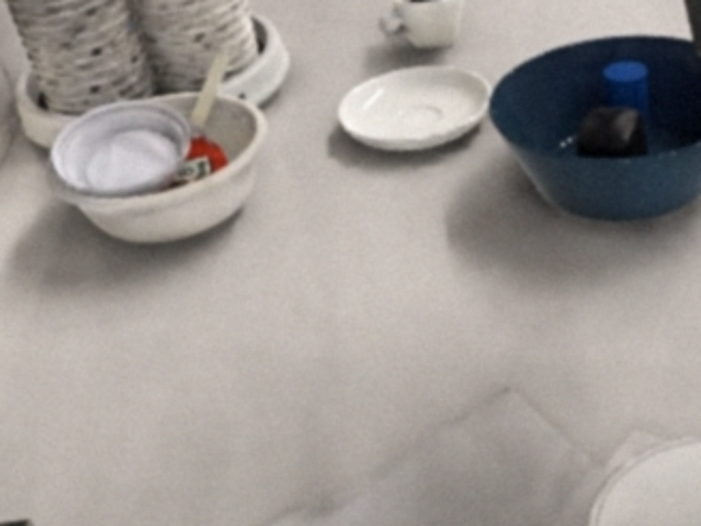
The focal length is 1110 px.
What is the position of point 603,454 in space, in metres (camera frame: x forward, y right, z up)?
(0.556, 0.130, -0.098)

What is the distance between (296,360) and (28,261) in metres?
0.249

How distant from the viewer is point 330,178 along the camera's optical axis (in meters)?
0.839

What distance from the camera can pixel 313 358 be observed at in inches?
26.31

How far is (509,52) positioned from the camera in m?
0.962

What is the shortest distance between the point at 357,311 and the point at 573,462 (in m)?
0.194

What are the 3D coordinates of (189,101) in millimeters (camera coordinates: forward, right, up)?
(870, -118, 120)

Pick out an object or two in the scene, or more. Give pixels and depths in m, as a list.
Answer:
- white bowl [227, 122]: 0.858 m

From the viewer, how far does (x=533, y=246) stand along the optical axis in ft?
2.359

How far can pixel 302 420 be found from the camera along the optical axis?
2.050 ft

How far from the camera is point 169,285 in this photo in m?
0.761

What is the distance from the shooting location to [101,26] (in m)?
0.900

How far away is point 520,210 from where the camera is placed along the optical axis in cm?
75.7
